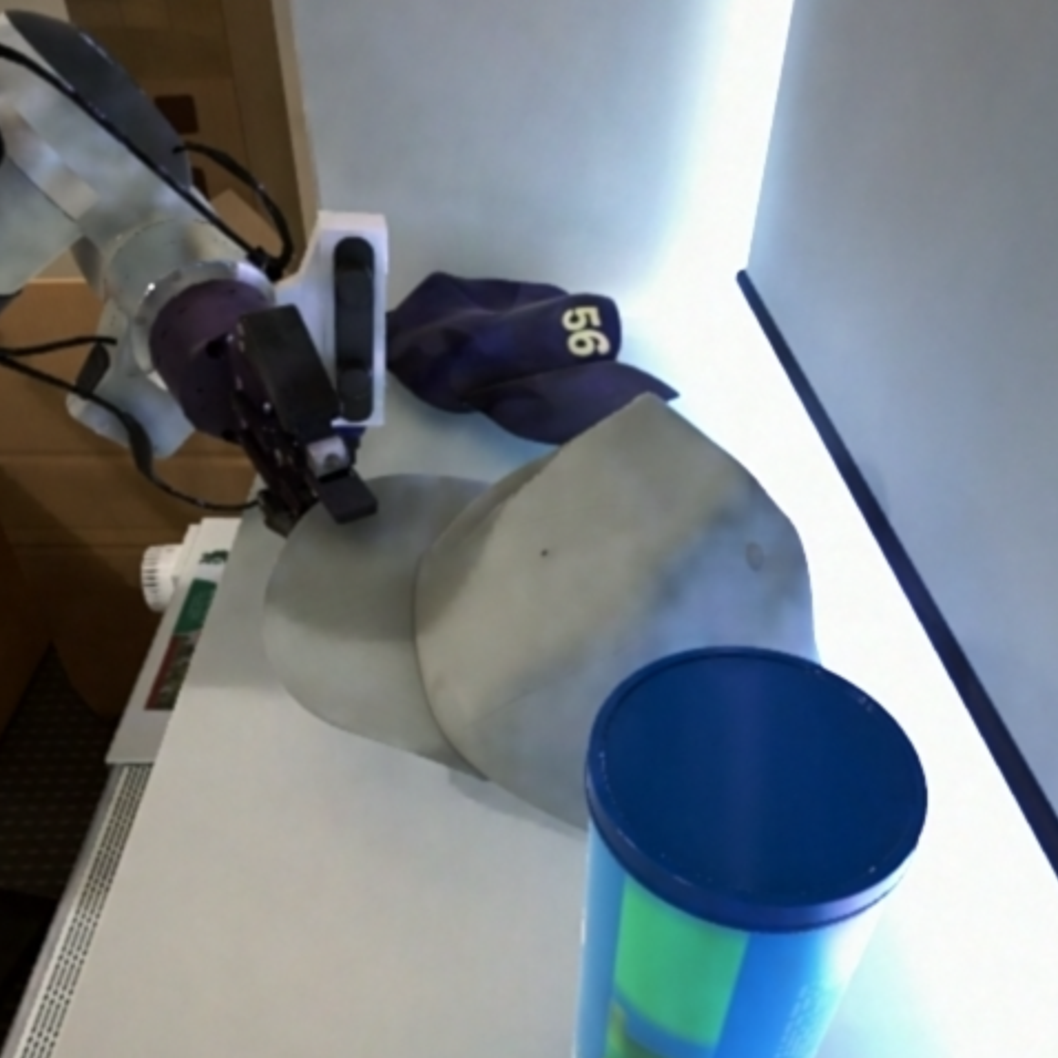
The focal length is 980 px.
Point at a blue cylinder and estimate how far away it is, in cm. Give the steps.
Position in the image: (735, 769)
Opposite edges: (589, 748), (924, 832)
Size in pixels = √((924 - 589)² + (832 - 748)²) = 345 px
Actual size ≈ 7.6 cm
Distance from the camera = focal length · actual size / size in pixels = 980 · 7.6 / 345 = 21.6 cm
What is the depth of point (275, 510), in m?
0.530
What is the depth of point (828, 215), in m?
0.661
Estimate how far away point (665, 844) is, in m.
0.209
